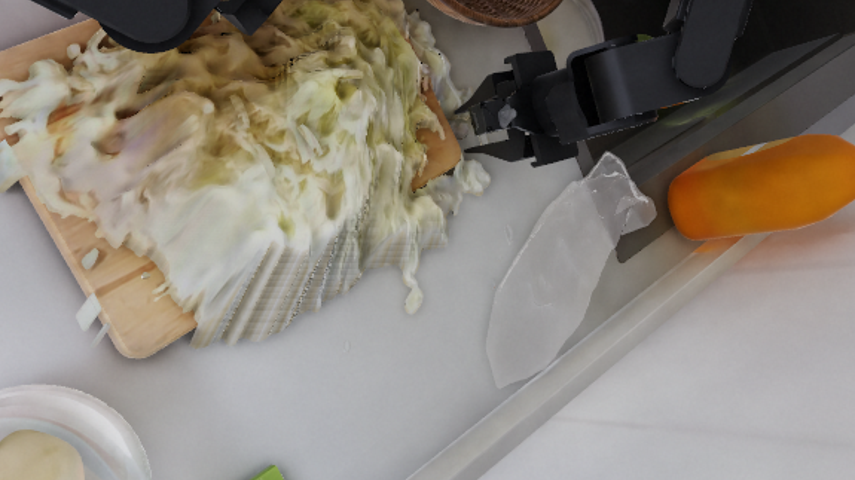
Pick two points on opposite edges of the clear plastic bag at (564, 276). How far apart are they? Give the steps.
Real size ~ 8.9 cm
Endpoints: (522, 247), (590, 295)
Size in the image = sqrt((590 - 522)**2 + (295 - 247)**2) = 83 px
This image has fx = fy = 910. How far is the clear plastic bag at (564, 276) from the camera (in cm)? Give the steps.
Depth = focal length * real size / size in the image = 910 * 8.9 / 83 = 97.6 cm
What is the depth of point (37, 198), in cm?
64.2
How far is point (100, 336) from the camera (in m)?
0.662
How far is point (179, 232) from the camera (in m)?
0.674
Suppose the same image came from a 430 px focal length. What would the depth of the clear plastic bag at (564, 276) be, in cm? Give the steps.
Depth = focal length * real size / size in the image = 430 * 8.9 / 83 = 46.1 cm
